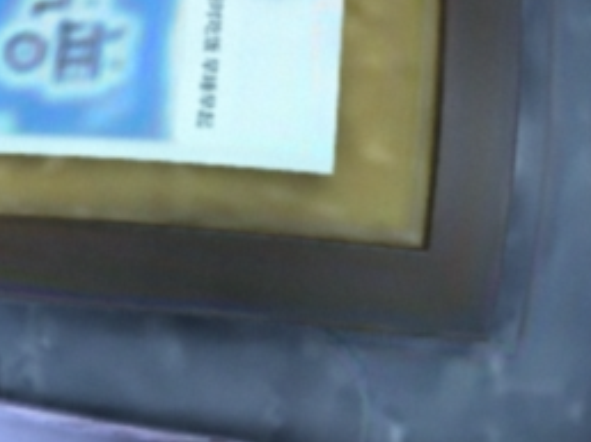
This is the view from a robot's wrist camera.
- Is pixel (379, 248) more than 100 millimeters from where the picture was taken?
- Yes.
- Is pixel (289, 69) more than 100 millimeters from where the picture was taken?
- Yes.
- Is pixel (113, 62) more than 100 millimeters from where the picture was taken?
- Yes.
